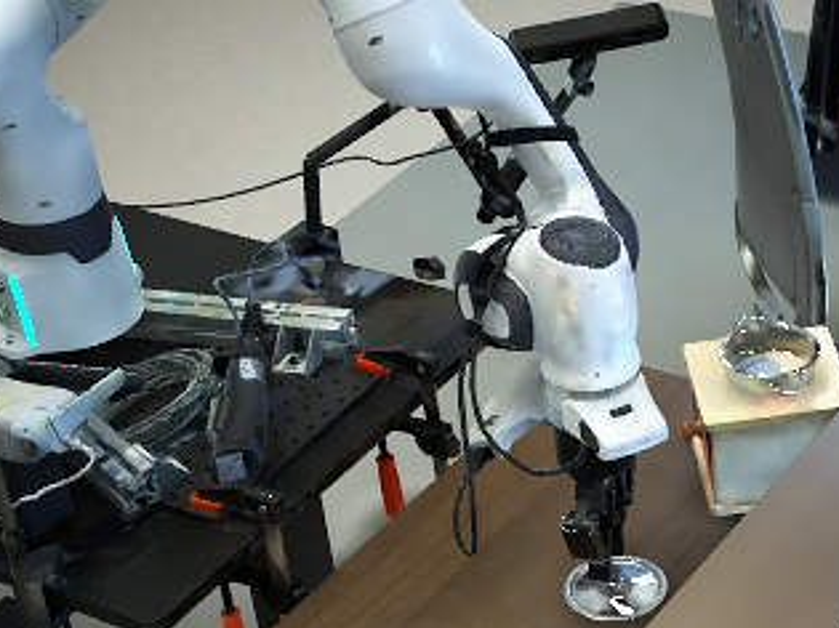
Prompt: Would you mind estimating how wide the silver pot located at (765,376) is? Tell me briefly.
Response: Somewhere near 0.10 m.

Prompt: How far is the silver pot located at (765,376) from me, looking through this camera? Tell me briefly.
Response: 2.12 m or so.

